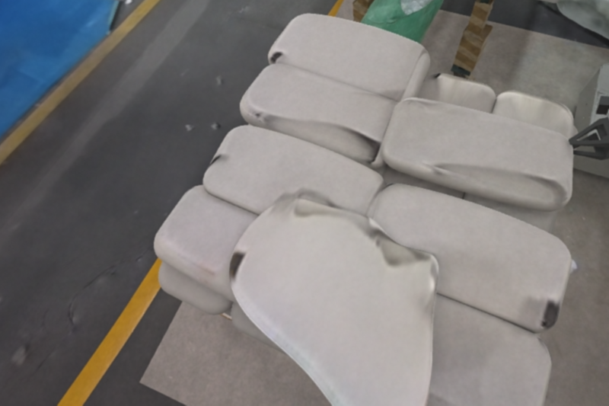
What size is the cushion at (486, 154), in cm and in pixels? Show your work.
True size ≈ 43.5 cm
Endpoints: (386, 128), (572, 178)
Apparent size = √((572 − 386)² + (178 − 128)²) = 193 px
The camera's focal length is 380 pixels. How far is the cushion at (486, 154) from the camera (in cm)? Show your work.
Depth = focal length × true size / apparent size = 380 × 43.5 / 193 = 85.6 cm
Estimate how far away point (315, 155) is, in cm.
94.3
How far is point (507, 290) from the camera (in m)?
0.78
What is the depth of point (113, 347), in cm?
166.8
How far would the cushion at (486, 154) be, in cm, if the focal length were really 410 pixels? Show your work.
Depth = focal length × true size / apparent size = 410 × 43.5 / 193 = 92.4 cm
